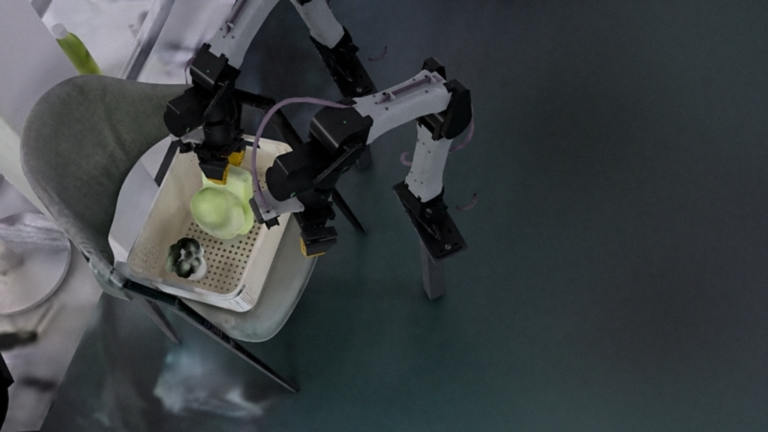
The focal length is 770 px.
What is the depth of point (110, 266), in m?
1.504
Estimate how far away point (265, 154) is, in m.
1.703
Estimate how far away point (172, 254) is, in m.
1.601
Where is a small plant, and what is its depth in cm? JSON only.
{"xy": [177, 259], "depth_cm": 160.5}
